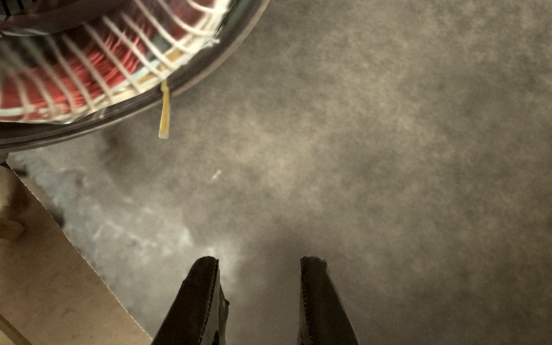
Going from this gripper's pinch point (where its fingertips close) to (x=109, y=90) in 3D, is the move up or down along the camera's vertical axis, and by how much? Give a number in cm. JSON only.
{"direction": "up", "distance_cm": 6.7}

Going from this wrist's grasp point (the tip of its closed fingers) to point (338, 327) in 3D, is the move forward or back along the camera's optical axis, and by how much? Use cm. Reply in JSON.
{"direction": "back", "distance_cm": 2.4}

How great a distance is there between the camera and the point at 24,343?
621 mm

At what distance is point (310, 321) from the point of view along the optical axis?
0.088 m

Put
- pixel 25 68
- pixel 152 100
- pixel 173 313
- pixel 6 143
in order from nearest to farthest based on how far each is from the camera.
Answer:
pixel 173 313, pixel 25 68, pixel 6 143, pixel 152 100

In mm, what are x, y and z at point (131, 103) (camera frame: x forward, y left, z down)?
(314, 88, -42)

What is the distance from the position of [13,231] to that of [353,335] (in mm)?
1119

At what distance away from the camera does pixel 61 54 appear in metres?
0.278

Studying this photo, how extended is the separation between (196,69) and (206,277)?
0.749 ft

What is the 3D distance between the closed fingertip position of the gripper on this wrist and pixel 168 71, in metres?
0.201

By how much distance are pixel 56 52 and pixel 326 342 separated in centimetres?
25.1

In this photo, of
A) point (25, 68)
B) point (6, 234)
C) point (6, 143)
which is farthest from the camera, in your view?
point (6, 234)

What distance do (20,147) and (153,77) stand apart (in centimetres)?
8.7

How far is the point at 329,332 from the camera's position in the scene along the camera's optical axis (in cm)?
8.5

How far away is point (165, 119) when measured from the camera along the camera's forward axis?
318mm

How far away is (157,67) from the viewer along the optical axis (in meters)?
0.284

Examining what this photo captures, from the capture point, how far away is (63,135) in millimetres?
306

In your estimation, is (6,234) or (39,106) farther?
(6,234)

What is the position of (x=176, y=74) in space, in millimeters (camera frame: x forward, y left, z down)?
(312, 60, -59)

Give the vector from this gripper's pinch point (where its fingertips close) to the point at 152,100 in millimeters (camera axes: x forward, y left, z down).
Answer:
(208, 73, -66)

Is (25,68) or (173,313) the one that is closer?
(173,313)

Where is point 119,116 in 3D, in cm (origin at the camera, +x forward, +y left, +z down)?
(31.7, 9.6, -3.4)

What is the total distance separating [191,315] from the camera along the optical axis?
0.089 metres

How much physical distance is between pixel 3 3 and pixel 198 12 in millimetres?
98

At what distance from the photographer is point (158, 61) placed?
28.2cm

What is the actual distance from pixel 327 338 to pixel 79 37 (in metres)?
0.254
